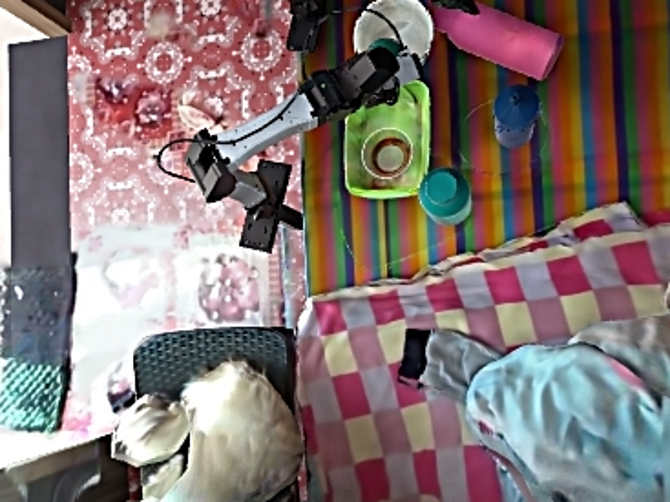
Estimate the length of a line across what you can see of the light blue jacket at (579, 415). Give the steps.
Real size: about 27.9 cm
Edges: (527, 487), (619, 363)
Apparent size = sqrt((619 - 527)^2 + (487 - 363)^2) = 154 px
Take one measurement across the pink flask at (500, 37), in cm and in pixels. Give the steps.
Real size: about 26.8 cm
Edges: (434, 12), (556, 59)
Apparent size = sqrt((556 - 434)^2 + (59 - 12)^2) = 131 px
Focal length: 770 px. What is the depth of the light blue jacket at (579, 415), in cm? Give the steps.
Depth = focal length * real size / apparent size = 770 * 27.9 / 154 = 139.5 cm
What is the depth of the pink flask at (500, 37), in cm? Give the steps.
Depth = focal length * real size / apparent size = 770 * 26.8 / 131 = 157.5 cm
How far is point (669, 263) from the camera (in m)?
1.519
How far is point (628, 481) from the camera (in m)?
1.355
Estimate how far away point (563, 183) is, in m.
1.600
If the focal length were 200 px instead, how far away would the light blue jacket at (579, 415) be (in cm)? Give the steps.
Depth = focal length * real size / apparent size = 200 * 27.9 / 154 = 36.2 cm
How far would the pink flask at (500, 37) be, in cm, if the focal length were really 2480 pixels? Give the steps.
Depth = focal length * real size / apparent size = 2480 * 26.8 / 131 = 507.4 cm
